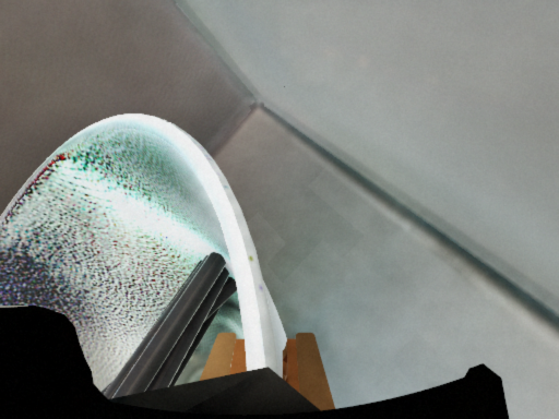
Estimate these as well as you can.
Which is farther out, point x=414, y=134 or the black chopstick located at x=164, y=344?
Options: point x=414, y=134 | the black chopstick located at x=164, y=344
the black chopstick located at x=164, y=344

How far into the scene is point x=356, y=36, counting from the camera?
Options: 4.8 in | 7.1 in | 3.3 in | 2.3 in
3.3 in

From where this photo was taken, how far away is point x=52, y=181?
Options: 10.5 in | 3.9 in | 6.4 in | 17.3 in
6.4 in

What is the direct line distance between point x=356, y=36 and the black chopstick located at x=164, y=344?
Options: 0.6 in | 2.4 in | 4.8 in | 1.2 in
4.8 in

How much distance separates the camera from point x=248, y=138?
Options: 4.6 in | 2.1 in | 1.0 in | 10.0 in
10.0 in

Which is the closer of the two, point x=319, y=392 or point x=460, y=251?
Options: point x=460, y=251 | point x=319, y=392
point x=319, y=392

